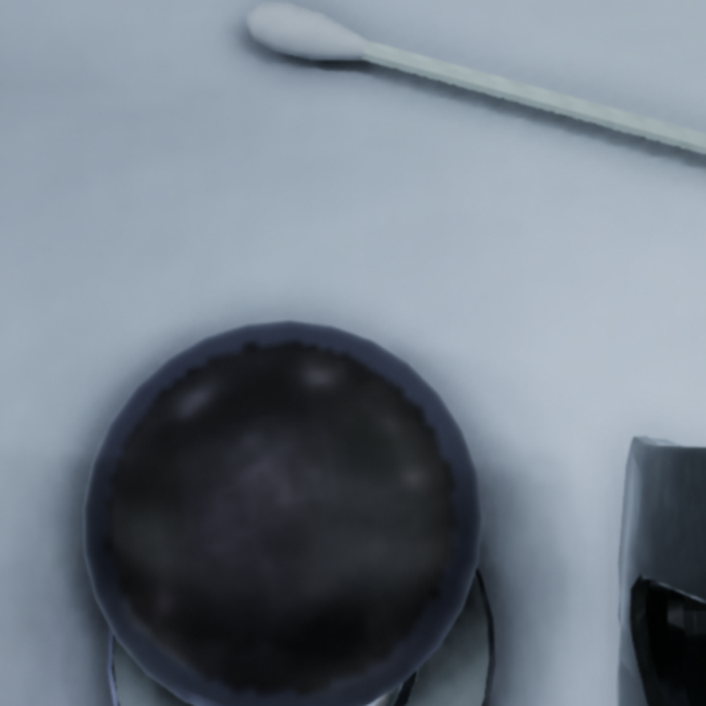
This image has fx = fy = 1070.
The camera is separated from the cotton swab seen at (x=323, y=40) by 102 mm.
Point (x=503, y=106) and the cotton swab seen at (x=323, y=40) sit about 19 mm from each other.
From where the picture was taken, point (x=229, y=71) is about 106 mm away.
